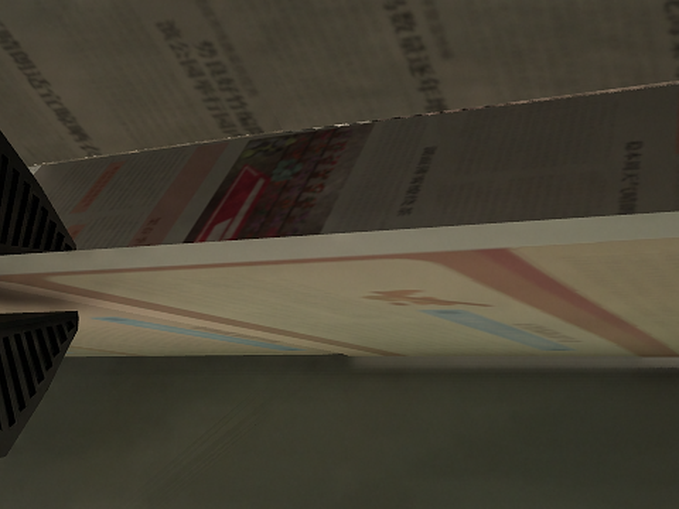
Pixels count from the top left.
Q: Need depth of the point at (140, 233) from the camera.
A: Around 44.8 cm.
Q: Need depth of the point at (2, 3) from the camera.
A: Around 28.1 cm.
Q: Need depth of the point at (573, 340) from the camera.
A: Around 23.6 cm.
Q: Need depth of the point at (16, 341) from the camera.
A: Around 17.7 cm.
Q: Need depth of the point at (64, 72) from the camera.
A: Around 29.8 cm.
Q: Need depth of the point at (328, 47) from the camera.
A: Around 26.0 cm.
